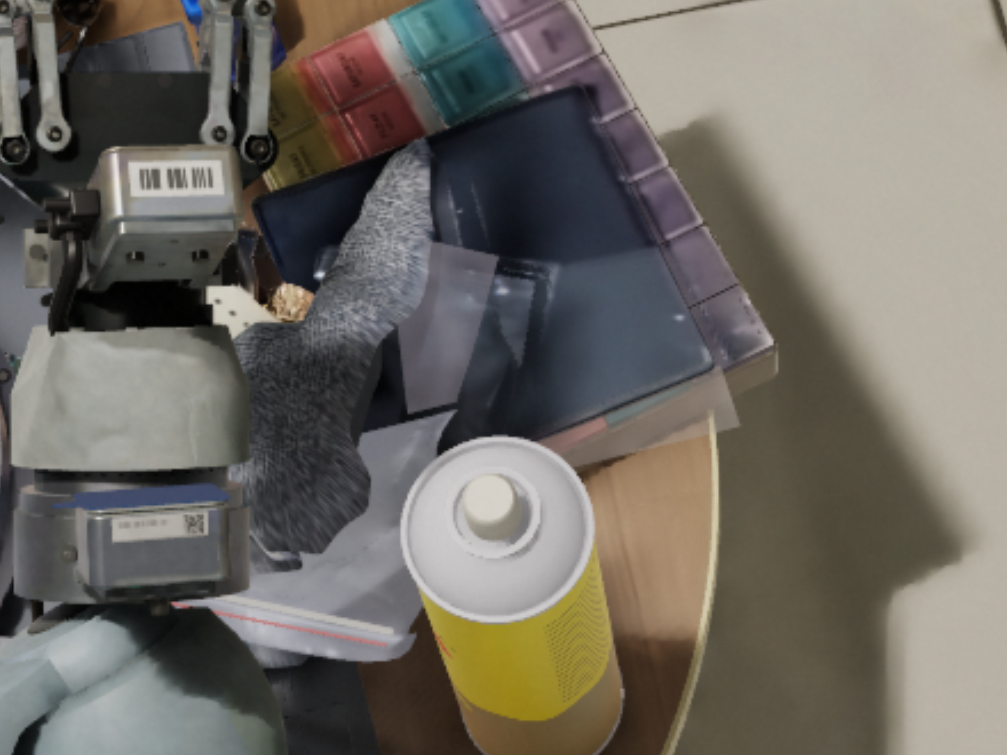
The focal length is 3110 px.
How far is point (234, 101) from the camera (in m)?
0.993
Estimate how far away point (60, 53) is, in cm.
140.4
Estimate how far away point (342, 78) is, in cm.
134.5
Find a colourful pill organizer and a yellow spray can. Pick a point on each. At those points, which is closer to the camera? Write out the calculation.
Colourful pill organizer: at (374, 69), depth ≈ 134.5 cm
Yellow spray can: at (522, 703), depth ≈ 113.4 cm
Depths: 113.4 < 134.5
Closer: yellow spray can
